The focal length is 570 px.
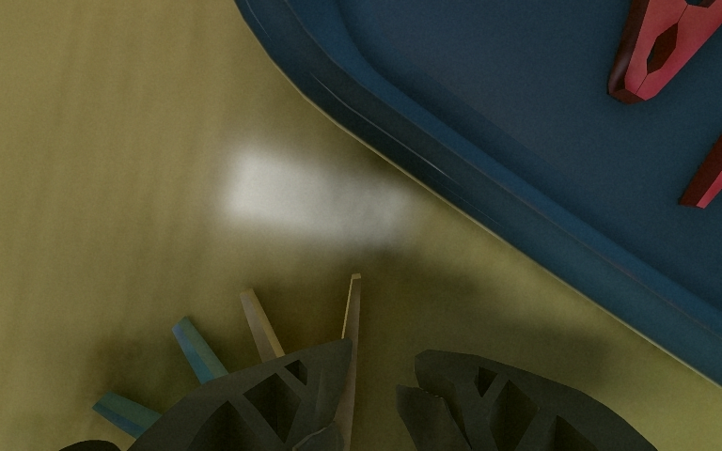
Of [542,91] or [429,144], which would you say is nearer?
[429,144]

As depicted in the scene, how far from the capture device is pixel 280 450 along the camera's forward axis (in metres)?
0.071

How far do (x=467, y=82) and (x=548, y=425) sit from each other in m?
0.093

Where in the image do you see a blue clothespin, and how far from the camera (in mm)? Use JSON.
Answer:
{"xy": [140, 416], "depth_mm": 145}

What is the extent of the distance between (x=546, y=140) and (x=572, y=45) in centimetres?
2.5

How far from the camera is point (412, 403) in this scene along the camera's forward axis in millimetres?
105

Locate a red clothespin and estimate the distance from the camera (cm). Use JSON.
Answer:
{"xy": [650, 25], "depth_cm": 13.6}

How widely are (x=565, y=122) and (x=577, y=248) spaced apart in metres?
0.080

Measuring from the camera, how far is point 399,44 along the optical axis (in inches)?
5.67

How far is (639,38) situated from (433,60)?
49 millimetres

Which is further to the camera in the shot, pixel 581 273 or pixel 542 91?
pixel 542 91

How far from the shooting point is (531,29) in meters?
0.145

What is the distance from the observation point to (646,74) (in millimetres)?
138

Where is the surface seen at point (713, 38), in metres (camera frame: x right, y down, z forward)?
(0.091, -0.048, 0.148)

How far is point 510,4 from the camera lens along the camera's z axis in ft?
0.474

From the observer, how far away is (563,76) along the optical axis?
14.7 centimetres

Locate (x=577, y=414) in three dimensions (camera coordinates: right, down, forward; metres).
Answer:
(0.030, 0.027, 0.080)

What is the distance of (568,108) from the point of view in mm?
148
